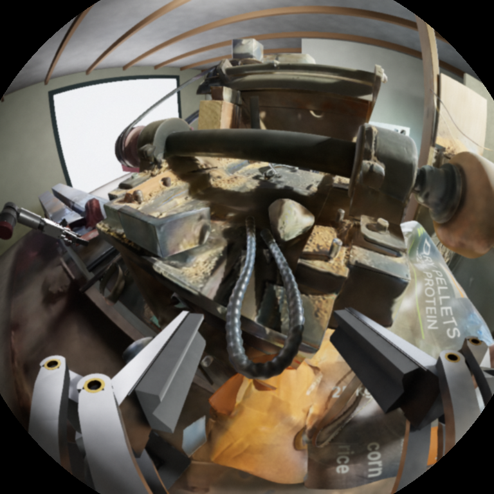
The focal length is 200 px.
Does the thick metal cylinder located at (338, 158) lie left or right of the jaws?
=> Hmm, right.
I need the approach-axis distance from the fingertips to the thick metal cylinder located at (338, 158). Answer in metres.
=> 0.083 metres along the approach axis.
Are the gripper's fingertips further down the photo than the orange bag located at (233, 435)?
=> No.
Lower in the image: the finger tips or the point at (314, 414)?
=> The point at (314, 414) is lower in the image.
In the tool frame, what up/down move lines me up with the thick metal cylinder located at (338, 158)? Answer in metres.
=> You'd move 0.136 metres up.
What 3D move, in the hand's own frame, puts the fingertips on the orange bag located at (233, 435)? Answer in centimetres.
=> Shift 3.5 centimetres left, 26.8 centimetres down and 9.3 centimetres forward.
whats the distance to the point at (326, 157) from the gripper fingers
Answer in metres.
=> It measures 0.181 metres.
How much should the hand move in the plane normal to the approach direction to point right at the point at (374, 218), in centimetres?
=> In the gripper's own frame, pointing the fingers straight at the point at (374, 218) calls for a shift of 11.3 centimetres right and 6.9 centimetres up.
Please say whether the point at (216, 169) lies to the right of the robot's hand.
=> no
